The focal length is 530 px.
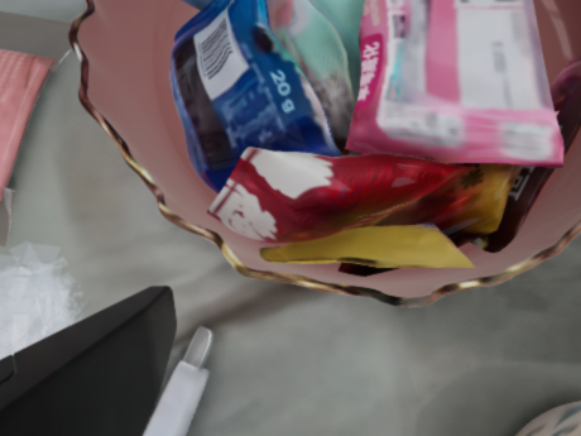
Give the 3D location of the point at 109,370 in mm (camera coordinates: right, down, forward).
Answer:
(-28, 24, 86)

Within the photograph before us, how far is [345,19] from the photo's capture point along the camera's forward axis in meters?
0.21

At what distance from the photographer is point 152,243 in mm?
253

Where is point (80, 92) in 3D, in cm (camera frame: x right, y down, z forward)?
(-7.0, -4.2, 18.2)

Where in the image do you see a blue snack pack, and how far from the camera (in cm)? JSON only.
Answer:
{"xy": [234, 108], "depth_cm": 21.1}

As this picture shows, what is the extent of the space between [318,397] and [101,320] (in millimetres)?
152

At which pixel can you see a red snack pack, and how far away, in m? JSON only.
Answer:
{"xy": [349, 190], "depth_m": 0.172}

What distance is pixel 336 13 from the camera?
8.48 inches

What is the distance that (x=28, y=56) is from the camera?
0.887 ft

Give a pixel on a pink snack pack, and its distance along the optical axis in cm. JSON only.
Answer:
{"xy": [419, 65], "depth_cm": 18.6}

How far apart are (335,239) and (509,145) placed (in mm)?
71

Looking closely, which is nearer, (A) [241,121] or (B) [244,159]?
(B) [244,159]

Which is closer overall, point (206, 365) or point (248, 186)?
point (248, 186)

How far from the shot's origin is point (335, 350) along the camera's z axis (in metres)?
0.23

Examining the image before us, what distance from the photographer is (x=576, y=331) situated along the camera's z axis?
0.22 metres

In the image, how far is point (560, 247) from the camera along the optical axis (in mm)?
161

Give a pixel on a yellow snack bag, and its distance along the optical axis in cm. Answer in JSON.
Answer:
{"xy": [389, 252], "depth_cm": 18.6}

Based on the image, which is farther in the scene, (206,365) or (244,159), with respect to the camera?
(206,365)

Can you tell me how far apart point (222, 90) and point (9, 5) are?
15.7 centimetres

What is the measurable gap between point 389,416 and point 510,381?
0.178 ft

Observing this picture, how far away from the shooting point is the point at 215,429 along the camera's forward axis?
0.746 feet
